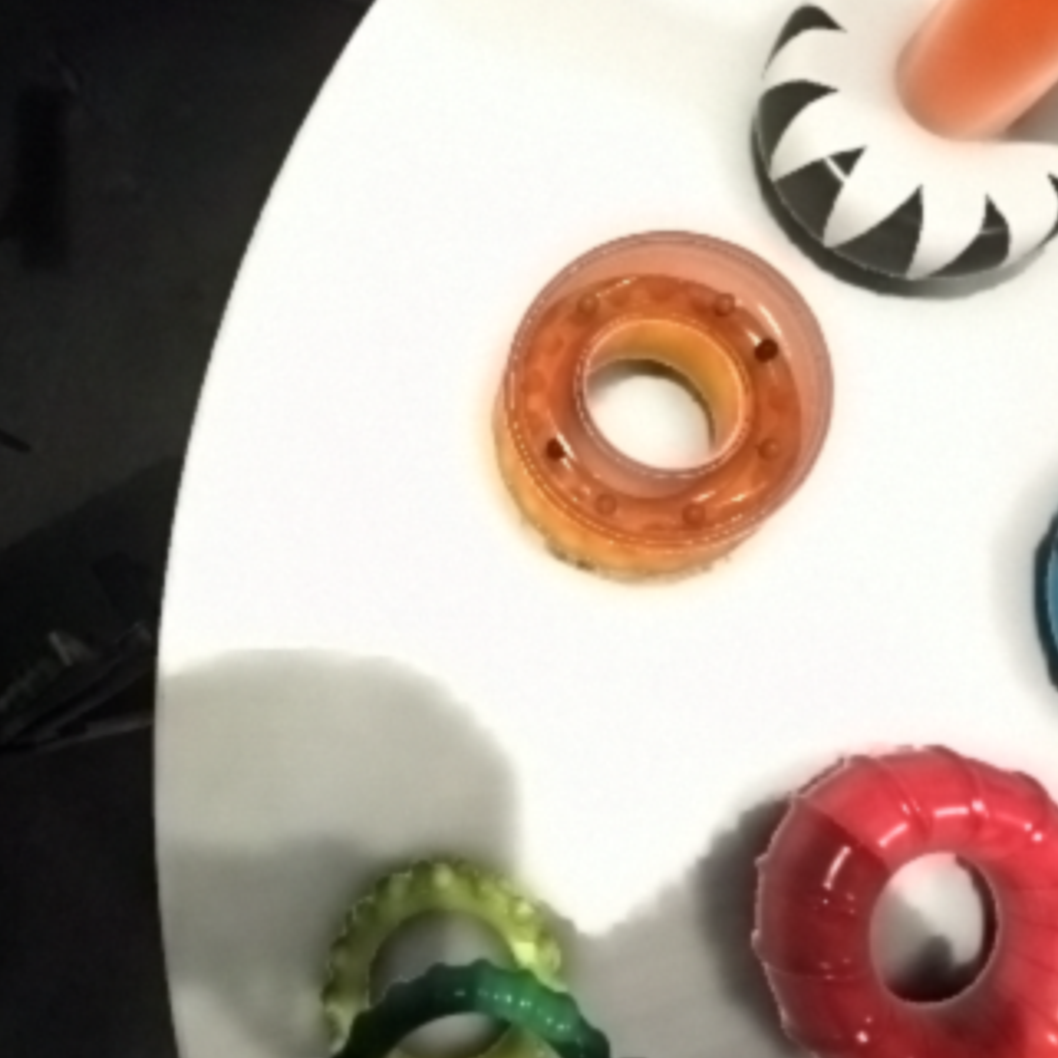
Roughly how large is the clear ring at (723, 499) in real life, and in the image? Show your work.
Actual size: about 7.8 cm
Edge pixels: (504, 392), (833, 392)
Size in pixels = 833 - 504 = 329 px
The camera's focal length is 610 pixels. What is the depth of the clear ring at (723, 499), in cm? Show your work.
Depth = focal length * actual size / size in pixels = 610 * 7.8 / 329 = 14.5 cm
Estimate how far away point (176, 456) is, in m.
1.298
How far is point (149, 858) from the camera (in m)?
1.225
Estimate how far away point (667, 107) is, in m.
0.202
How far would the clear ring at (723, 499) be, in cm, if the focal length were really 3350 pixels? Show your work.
Depth = focal length * actual size / size in pixels = 3350 * 7.8 / 329 = 79.4 cm
